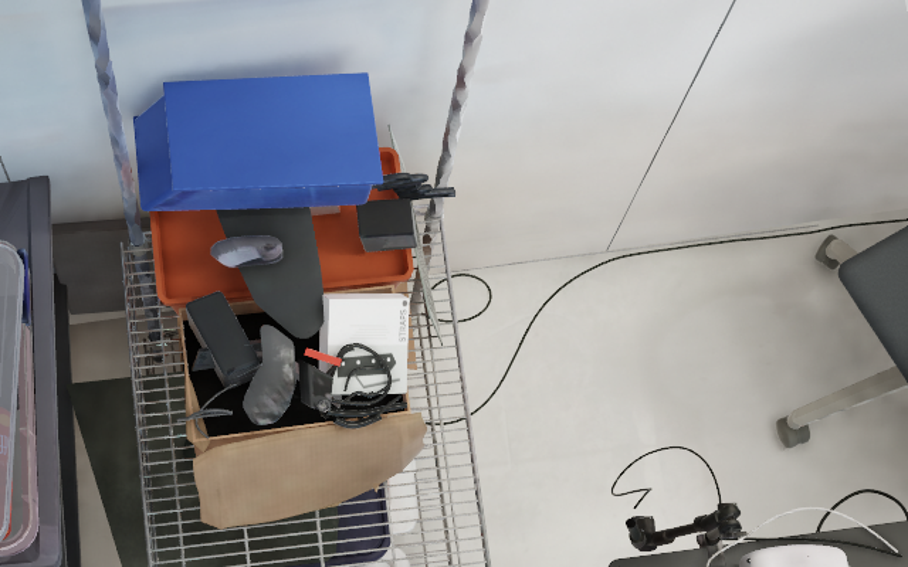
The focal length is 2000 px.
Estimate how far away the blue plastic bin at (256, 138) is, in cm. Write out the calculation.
Real size ≈ 19.0 cm
Edges: (254, 78), (260, 208)
Size in pixels = √((260 − 254)² + (208 − 78)²) = 130 px
Distance from the camera = focal length × real size ÷ size in pixels = 2000 × 19.0 ÷ 130 = 292.3 cm
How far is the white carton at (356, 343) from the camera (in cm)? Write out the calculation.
Real size ≈ 13.3 cm
Edges: (319, 343), (407, 343)
Size in pixels = 407 − 319 = 88 px
Distance from the camera = focal length × real size ÷ size in pixels = 2000 × 13.3 ÷ 88 = 302.3 cm
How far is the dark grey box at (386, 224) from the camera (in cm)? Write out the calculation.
Real size ≈ 8.7 cm
Edges: (359, 227), (415, 222)
Size in pixels = √((415 − 359)² + (227 − 222)²) = 56 px
Distance from the camera = focal length × real size ÷ size in pixels = 2000 × 8.7 ÷ 56 = 310.7 cm
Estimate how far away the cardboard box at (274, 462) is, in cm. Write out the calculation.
Real size ≈ 35.9 cm
Edges: (194, 476), (422, 439)
Size in pixels = √((422 − 194)² + (476 − 439)²) = 231 px
Distance from the camera = focal length × real size ÷ size in pixels = 2000 × 35.9 ÷ 231 = 310.8 cm
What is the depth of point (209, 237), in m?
3.159
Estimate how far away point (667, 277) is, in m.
4.158
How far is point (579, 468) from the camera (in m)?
4.020
